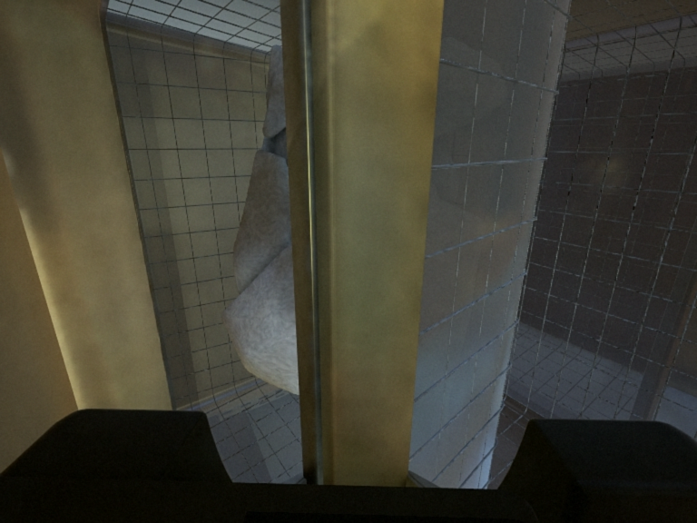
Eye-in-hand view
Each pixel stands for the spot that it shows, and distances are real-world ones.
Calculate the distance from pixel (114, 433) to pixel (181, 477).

distance from pixel (114, 433) to pixel (181, 477) is roughly 1.0 cm

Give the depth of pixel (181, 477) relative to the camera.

Seen from the camera, pixel (181, 477) lies at a depth of 4.3 cm.

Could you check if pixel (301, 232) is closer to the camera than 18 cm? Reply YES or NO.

YES.

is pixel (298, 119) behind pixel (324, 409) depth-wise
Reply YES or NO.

NO.

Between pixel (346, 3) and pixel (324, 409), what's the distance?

Measured point to point, pixel (346, 3) and pixel (324, 409) are 10.1 cm apart.

